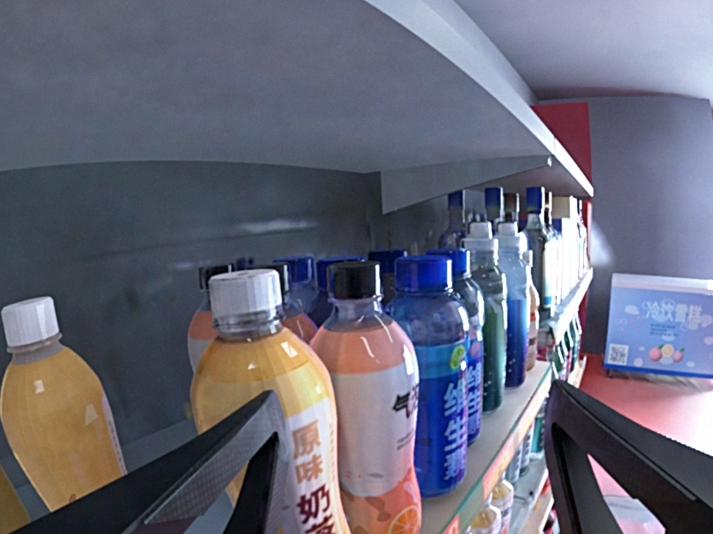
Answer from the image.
Can you tell me the distance from the gripper's fingers to the spot at pixel (409, 457)? Round it.
Answer: 13 centimeters.
Can you tell me the distance from the gripper's fingers to the spot at pixel (519, 373)? Round it.
Answer: 41 centimeters.
Can you tell me the distance from the gripper's fingers to the spot at pixel (286, 504)? Round it.
Answer: 9 centimeters.
